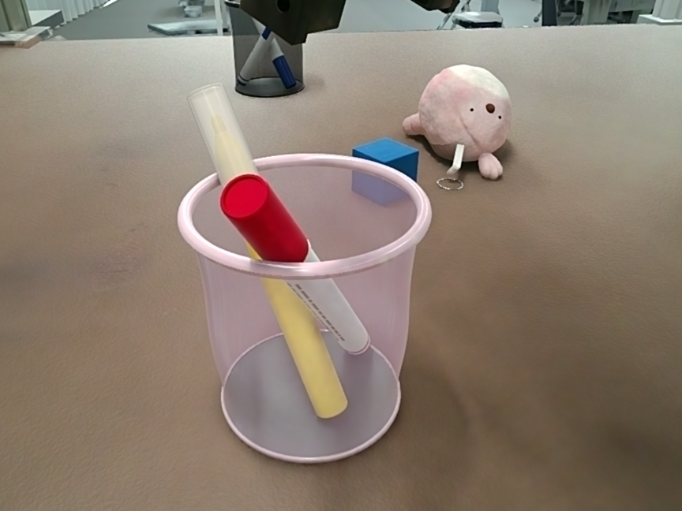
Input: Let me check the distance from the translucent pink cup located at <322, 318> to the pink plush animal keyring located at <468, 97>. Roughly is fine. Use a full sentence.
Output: Measured point to point, the translucent pink cup located at <322, 318> and the pink plush animal keyring located at <468, 97> are 13 inches apart.
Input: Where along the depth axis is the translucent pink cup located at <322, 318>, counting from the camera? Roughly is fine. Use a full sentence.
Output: The translucent pink cup located at <322, 318> sits 7 inches from the camera.
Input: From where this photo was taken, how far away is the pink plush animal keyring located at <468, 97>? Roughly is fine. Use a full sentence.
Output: The distance from the camera to the pink plush animal keyring located at <468, 97> comes out to 17 inches.
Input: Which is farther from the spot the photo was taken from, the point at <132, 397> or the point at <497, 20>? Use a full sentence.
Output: Of the point at <132, 397> and the point at <497, 20>, the one with the larger depth is the point at <497, 20>.
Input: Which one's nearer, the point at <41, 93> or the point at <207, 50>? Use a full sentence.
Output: Comparing the point at <41, 93> and the point at <207, 50>, the smaller distance from the camera belongs to the point at <41, 93>.
